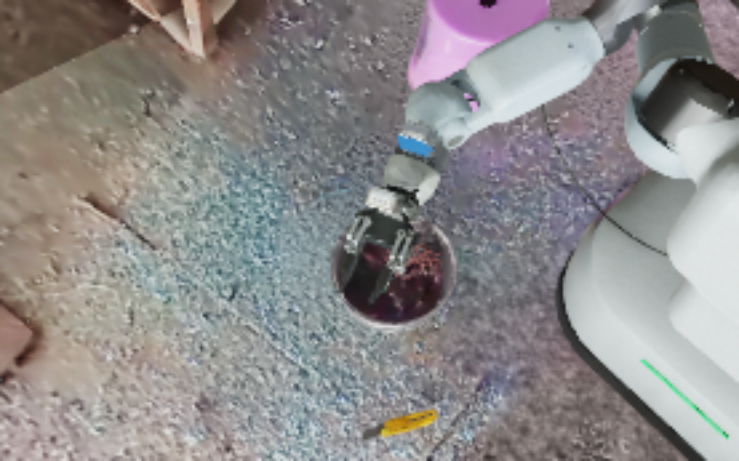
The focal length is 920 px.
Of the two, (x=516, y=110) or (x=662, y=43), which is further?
(x=516, y=110)

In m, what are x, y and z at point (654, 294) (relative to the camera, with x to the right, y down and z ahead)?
(0.439, 0.097, 1.507)

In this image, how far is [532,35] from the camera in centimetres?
134.4

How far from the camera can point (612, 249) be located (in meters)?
1.547

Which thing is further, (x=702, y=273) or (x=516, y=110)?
(x=516, y=110)

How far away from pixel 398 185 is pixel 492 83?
0.657 ft

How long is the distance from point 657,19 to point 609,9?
0.116m

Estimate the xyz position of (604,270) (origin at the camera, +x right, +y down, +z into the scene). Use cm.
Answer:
(37.2, 6.1, 153.8)

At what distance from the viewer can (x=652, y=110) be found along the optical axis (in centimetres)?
107.8

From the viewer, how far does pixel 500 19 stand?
5.857 feet

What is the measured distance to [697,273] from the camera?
112.8cm

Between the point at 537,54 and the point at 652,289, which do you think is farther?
the point at 652,289

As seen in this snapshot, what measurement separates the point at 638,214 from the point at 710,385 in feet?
0.936

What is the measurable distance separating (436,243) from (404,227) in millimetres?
491

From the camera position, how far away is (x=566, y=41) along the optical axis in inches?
52.49

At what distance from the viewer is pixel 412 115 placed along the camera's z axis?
133.8cm

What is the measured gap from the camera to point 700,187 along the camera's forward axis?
41.87 inches

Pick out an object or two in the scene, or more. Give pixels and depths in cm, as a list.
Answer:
- round metal container [441,243]: 176.0 cm
